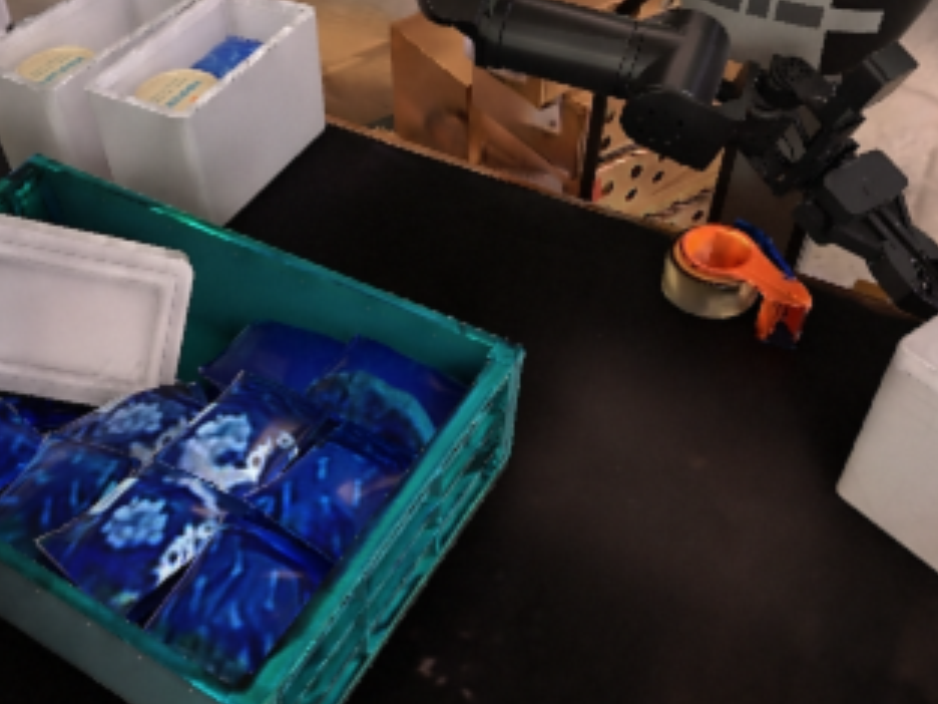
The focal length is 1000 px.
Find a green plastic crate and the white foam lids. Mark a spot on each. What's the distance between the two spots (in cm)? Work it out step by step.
Green plastic crate: at (118, 651), depth ≈ 74.3 cm
White foam lids: at (91, 326), depth ≈ 98.9 cm
Offset across the image ≈ 27.1 cm
Depth offset = 98.9 - 74.3 = 24.6 cm
Straight-line distance = √(offset across the image² + depth offset²) = √(27.1² + 24.6²) = 36.6 cm
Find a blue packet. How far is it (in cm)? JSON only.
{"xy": [398, 401], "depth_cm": 90.9}
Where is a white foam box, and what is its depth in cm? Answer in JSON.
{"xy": [912, 491], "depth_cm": 85.1}
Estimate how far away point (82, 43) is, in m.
1.375
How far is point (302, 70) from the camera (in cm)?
130.5
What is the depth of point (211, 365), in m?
1.034
